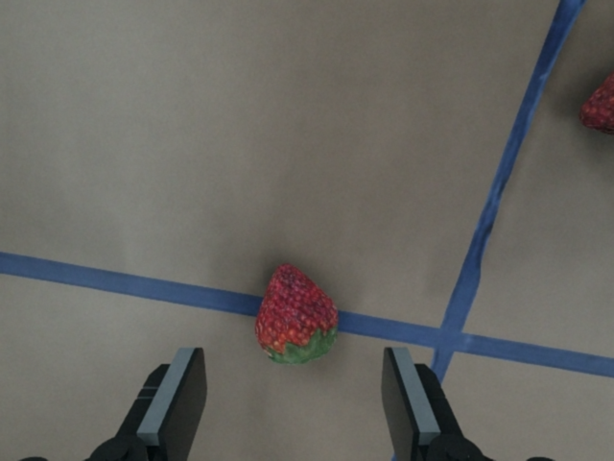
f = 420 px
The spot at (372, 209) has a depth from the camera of 0.165 metres.
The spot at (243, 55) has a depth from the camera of 0.146 metres.
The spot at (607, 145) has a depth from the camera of 0.157 metres.
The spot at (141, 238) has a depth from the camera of 0.169 metres.
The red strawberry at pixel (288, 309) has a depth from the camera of 0.151 metres.
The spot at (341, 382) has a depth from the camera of 0.194 metres.
